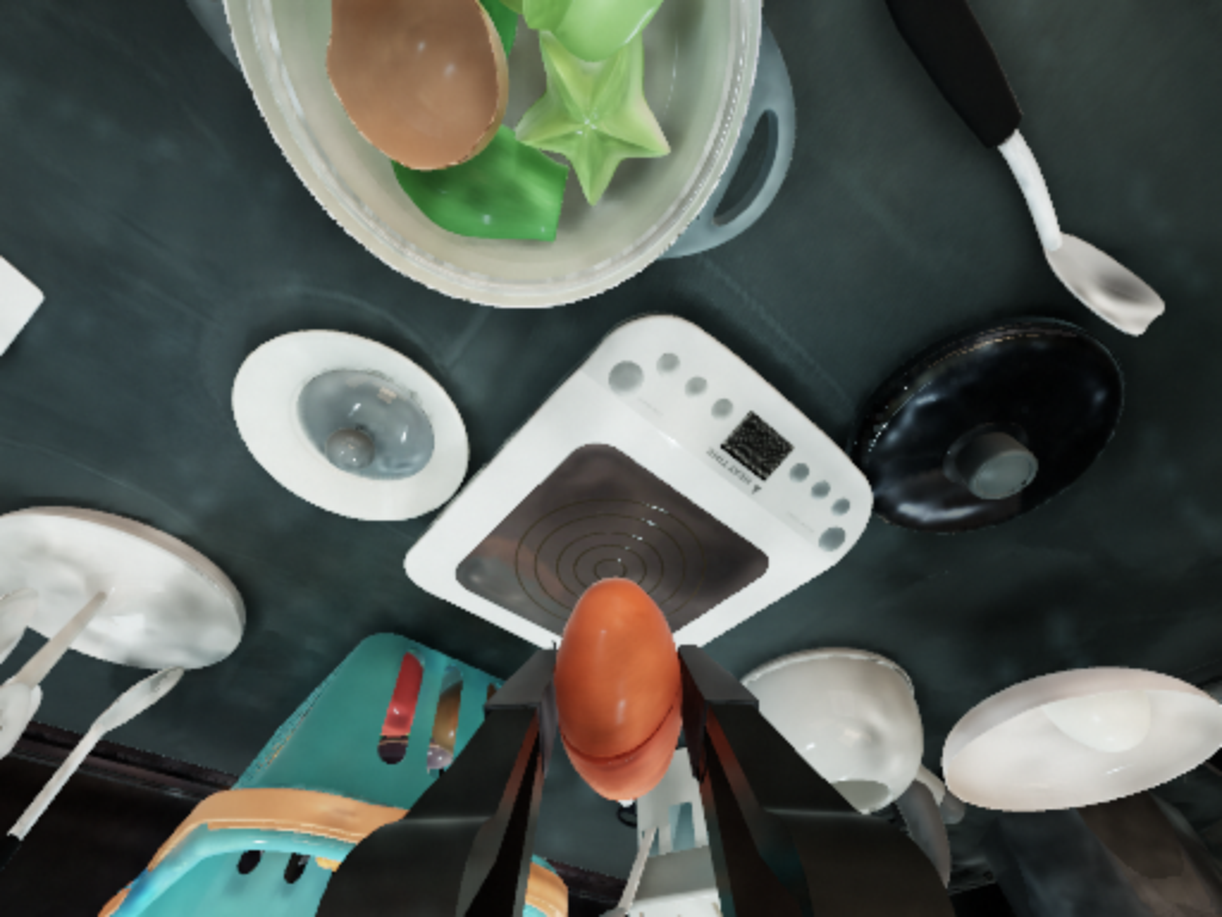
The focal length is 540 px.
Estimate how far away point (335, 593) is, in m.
0.319
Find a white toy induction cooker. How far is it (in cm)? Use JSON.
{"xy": [717, 488], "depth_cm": 22.4}
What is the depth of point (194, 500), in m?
0.277
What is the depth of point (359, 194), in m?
0.145
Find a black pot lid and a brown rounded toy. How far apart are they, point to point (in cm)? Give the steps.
Black pot lid: pixel (941, 414), depth ≈ 22.4 cm
Brown rounded toy: pixel (428, 72), depth ≈ 15.3 cm
Gap across the image ≈ 21.0 cm
Depth gap = 22.4 - 15.3 = 7.1 cm
Total distance = sqrt(gap across the image^2 + depth gap^2) = sqrt(21.0^2 + 7.1^2) = 22.2 cm
